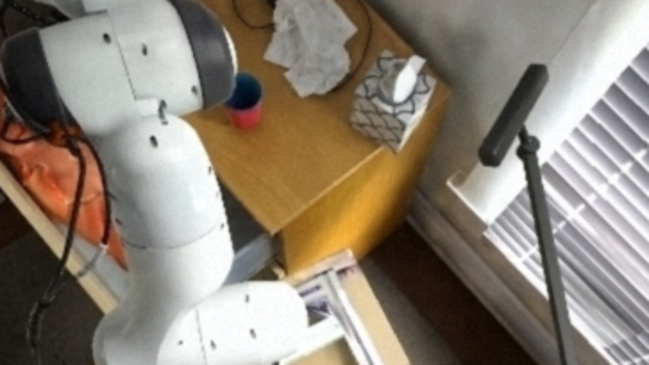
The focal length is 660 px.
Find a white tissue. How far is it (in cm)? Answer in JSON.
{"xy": [295, 27], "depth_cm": 130.7}
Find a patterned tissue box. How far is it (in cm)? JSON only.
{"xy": [388, 99], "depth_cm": 119.9}
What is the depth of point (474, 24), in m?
1.23
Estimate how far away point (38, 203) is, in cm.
139.3
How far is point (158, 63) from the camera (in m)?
0.61
